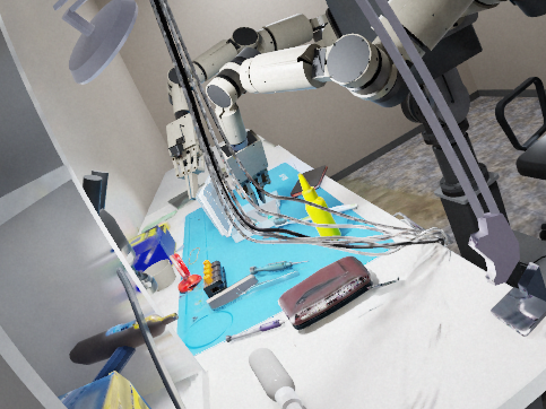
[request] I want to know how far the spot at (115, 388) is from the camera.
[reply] I'd say 14.1 inches.
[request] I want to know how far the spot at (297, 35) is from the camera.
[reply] I'd say 47.0 inches.
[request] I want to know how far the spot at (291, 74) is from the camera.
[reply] I'd say 23.9 inches.
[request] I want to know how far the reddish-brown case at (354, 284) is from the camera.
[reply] I'd say 20.4 inches.
